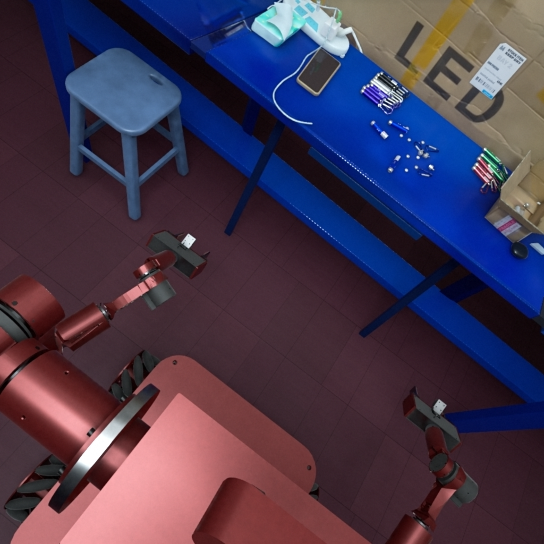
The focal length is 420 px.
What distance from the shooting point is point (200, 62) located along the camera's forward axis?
207.2 centimetres

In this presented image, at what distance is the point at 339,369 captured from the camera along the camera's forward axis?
5.369 ft

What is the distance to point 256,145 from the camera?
1847 mm

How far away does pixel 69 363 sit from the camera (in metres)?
0.54

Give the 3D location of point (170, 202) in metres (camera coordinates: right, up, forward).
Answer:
(-0.421, 0.289, 1.729)

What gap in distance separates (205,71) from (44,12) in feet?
3.33

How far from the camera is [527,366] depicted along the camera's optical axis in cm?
176.0

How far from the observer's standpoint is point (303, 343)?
1640 mm

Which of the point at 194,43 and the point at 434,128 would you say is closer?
the point at 194,43

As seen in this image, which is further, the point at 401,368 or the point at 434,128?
the point at 401,368

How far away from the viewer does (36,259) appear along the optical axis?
4.927 feet

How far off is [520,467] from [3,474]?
1864 mm

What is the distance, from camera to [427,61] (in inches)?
47.46

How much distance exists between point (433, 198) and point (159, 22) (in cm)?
89.7

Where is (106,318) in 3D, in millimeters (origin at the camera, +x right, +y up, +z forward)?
(-378, -106, 948)

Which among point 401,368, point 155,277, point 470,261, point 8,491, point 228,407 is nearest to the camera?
point 155,277

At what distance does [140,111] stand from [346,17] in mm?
696
